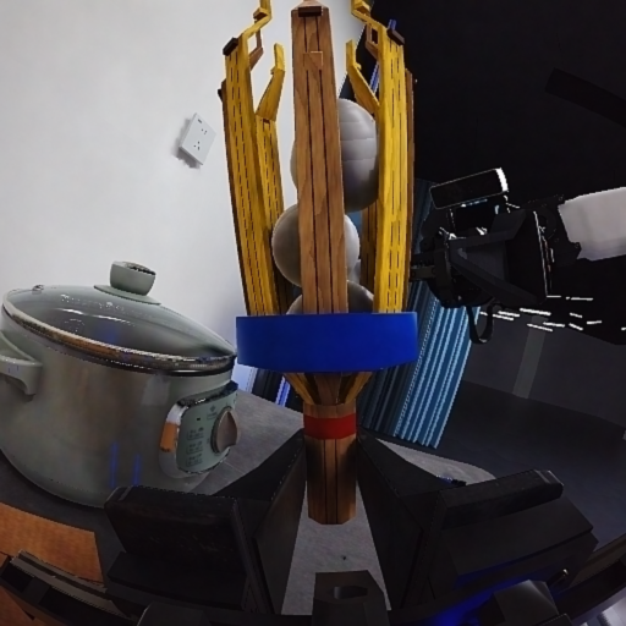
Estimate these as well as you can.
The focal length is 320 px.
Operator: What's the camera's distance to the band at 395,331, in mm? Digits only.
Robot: 94
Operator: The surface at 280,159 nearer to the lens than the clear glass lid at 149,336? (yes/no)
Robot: No
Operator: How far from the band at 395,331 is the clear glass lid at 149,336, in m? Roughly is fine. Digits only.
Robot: 0.17
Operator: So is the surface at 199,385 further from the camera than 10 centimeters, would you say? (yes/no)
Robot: Yes
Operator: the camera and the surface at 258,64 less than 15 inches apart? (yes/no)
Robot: No
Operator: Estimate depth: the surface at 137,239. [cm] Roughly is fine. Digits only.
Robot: 55
